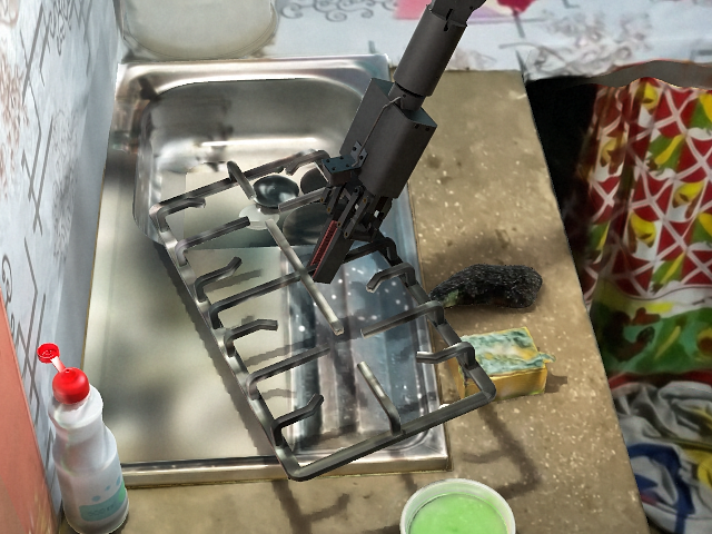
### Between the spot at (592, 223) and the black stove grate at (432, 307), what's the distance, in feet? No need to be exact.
around 3ft

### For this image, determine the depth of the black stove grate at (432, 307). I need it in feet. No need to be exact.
around 5ft

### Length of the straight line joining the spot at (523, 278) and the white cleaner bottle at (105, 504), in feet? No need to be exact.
around 2ft

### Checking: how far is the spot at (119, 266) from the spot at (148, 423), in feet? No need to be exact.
around 1ft

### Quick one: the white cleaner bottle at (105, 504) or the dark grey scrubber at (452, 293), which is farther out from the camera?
the dark grey scrubber

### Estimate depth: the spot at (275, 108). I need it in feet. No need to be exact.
around 7ft

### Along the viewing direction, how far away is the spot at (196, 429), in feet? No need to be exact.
around 5ft

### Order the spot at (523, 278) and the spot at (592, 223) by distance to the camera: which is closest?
the spot at (523, 278)

